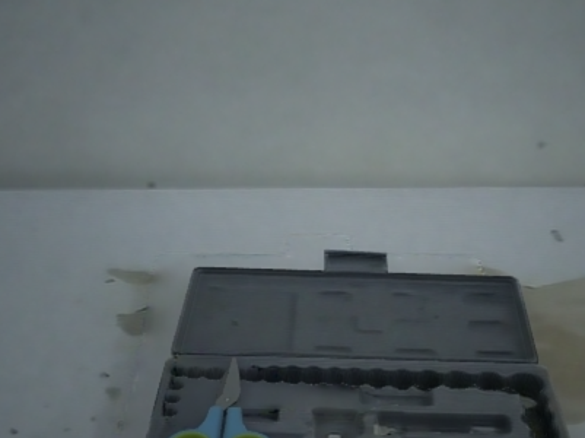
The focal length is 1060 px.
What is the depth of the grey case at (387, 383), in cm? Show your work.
Physical span ≈ 24.9 cm
Opposite edges: (160, 376), (555, 389)
Span in the image = sqrt((555 - 160)^2 + (389 - 376)^2) = 395 px
Distance = focal length * physical span / span in the image = 1060 * 24.9 / 395 = 66.8 cm
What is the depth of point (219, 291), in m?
0.80
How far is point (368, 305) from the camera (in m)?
0.79
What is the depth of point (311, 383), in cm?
68.5
